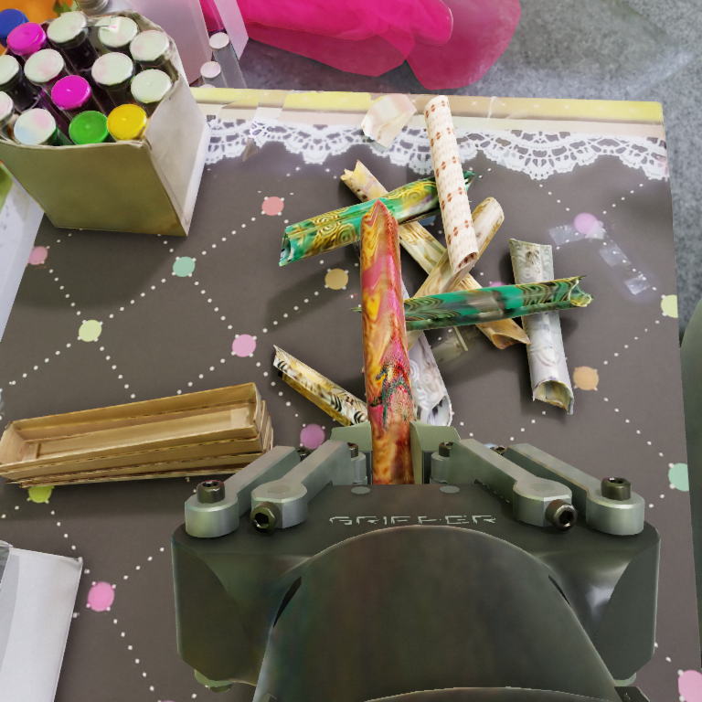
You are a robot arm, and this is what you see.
Question: Please state the horizontal and vertical adjustment that aligns the gripper's axis with the yellow-capped container at column 121, row 127.
Answer: 135 mm to the left and 131 mm up

Question: Tell me how the hand must move, in its own frame, to be at the white box at column 45, row 579.
Answer: 159 mm to the left, 84 mm down and 38 mm forward

Question: Am I, at my fingertips, closer than 500 mm to the cream roll at column 439, row 132? Write 1 for yes and 0 for no.
Answer: 1

Question: Approach-axis distance from fingertips to the yellow-capped container at column 121, row 127, please.
Answer: 96 mm

